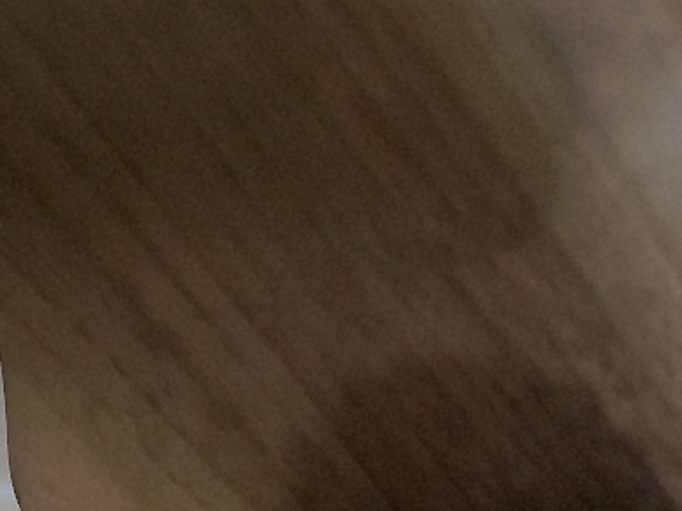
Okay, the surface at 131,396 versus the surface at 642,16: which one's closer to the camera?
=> surface at 642,16
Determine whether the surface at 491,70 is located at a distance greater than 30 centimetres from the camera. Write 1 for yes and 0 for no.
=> 0
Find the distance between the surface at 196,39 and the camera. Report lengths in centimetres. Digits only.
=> 14.5
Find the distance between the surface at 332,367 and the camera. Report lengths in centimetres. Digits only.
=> 15.9
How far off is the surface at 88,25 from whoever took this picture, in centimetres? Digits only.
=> 14.5
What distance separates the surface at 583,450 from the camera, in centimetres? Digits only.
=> 16.2
